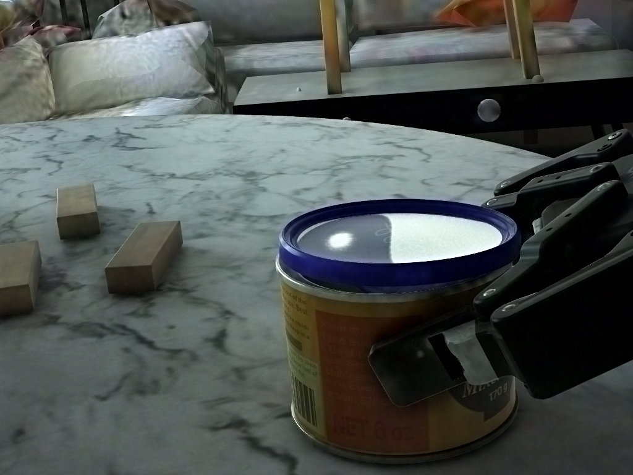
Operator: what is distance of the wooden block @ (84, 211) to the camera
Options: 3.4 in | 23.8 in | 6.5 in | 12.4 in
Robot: 23.8 in
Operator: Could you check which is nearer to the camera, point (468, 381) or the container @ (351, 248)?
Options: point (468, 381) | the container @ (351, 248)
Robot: point (468, 381)
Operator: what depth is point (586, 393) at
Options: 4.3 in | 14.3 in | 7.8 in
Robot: 14.3 in
